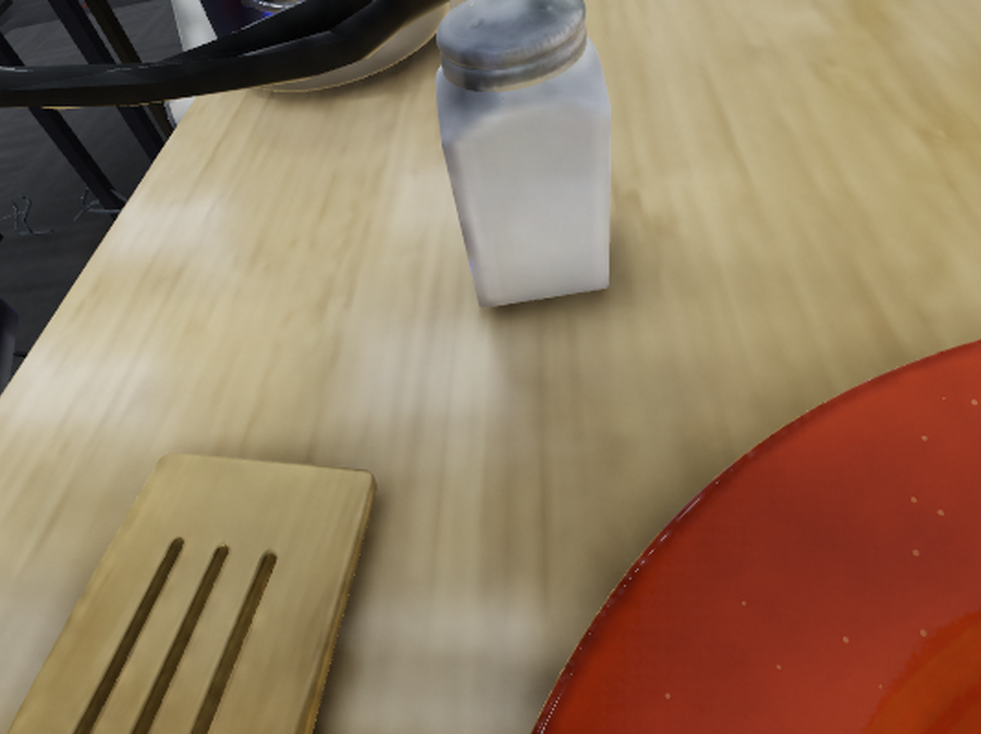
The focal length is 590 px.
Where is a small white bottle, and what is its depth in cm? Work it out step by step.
Position in the image: (558, 109)
Edges: (443, 157), (610, 139)
Size in pixels = sqrt((610 - 443)**2 + (157 - 139)**2) = 168 px
Real size ~ 3.5 cm
Distance = focal length * real size / size in pixels = 590 * 3.5 / 168 = 12.3 cm
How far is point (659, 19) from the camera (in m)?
0.246
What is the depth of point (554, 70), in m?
0.117
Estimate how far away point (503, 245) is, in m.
0.147
